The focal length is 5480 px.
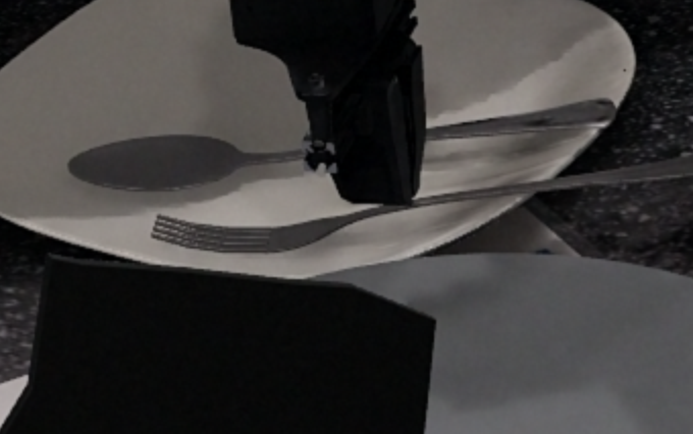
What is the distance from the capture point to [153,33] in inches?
75.14

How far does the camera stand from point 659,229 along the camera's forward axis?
178.3cm

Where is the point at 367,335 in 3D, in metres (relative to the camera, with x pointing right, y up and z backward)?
(0.005, -0.028, -1.279)

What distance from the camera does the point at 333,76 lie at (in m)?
1.673

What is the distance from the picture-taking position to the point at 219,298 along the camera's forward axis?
1254 millimetres

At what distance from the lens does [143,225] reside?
1800mm

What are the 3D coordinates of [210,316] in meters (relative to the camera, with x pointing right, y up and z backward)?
(-0.031, -0.023, -1.256)

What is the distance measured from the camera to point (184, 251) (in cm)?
177.2

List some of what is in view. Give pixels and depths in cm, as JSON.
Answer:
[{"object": "silver utensil", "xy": [170, 168], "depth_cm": 183.3}, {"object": "silver fork", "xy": [278, 243], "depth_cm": 177.7}]

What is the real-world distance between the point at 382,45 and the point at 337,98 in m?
0.027

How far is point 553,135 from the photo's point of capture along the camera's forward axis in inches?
71.51

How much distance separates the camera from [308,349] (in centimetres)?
127.3

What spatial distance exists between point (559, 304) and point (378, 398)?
0.436 meters

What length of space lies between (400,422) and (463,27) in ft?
2.000

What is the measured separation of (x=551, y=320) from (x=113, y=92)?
23.2 centimetres
